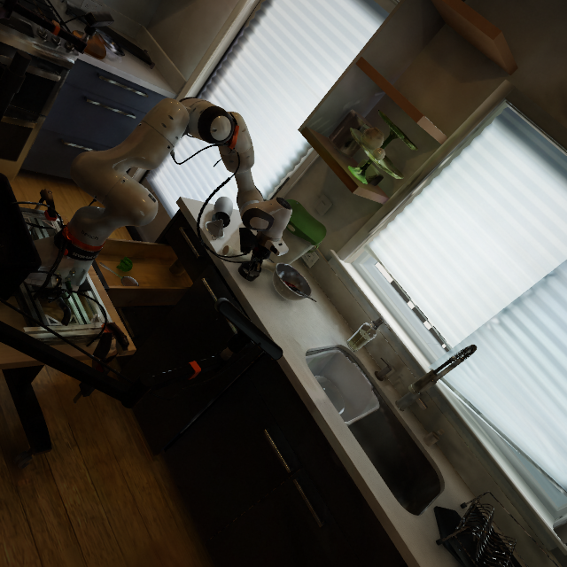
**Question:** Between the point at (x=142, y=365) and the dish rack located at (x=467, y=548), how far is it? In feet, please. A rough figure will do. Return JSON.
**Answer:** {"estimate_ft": 5}

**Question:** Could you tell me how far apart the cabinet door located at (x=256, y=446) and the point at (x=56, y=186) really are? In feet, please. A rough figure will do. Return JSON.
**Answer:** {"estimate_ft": 7}

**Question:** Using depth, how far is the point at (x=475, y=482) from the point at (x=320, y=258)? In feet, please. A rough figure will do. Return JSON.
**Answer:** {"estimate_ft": 4}

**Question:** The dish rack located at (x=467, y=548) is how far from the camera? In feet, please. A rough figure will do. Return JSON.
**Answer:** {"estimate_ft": 5}

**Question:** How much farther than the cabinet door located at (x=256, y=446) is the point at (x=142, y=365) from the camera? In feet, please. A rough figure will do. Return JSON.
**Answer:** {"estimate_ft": 1}

